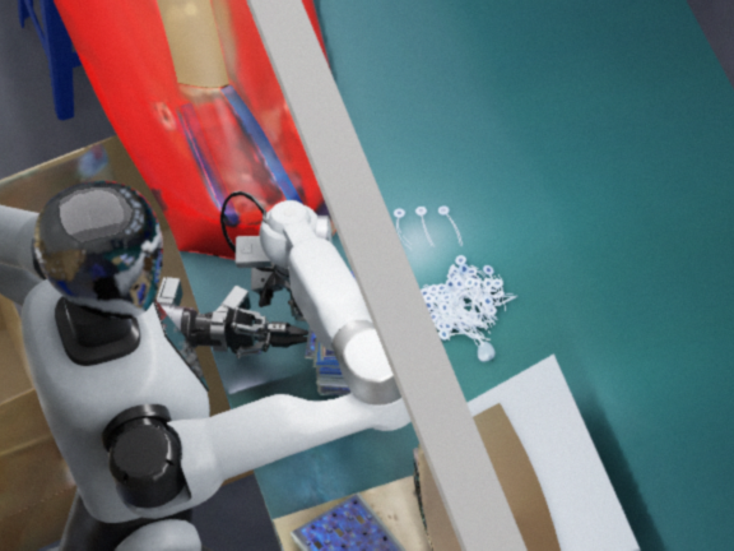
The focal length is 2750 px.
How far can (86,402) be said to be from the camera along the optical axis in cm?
384.0

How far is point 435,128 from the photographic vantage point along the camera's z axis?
187.11 inches

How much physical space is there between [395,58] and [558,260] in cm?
54.3

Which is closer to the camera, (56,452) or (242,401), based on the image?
(242,401)

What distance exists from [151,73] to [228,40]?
0.146m

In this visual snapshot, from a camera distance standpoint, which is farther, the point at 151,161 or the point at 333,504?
the point at 151,161

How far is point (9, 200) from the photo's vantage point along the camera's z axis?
4939 millimetres

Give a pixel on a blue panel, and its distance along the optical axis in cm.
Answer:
(362, 535), 422.5 cm

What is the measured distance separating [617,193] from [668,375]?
38.8 centimetres

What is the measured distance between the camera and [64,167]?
4941mm

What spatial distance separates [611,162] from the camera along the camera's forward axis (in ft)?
15.353

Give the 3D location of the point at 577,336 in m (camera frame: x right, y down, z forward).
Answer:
(0.342, 0.098, 4.456)

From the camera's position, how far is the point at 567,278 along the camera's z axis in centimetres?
453.1

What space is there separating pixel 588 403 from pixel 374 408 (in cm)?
64.4

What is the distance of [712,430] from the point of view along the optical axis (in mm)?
4325

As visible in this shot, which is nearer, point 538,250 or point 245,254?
point 245,254

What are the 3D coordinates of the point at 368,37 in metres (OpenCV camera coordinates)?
(0.003, -0.423, 4.895)

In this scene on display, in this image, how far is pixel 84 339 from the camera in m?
3.851
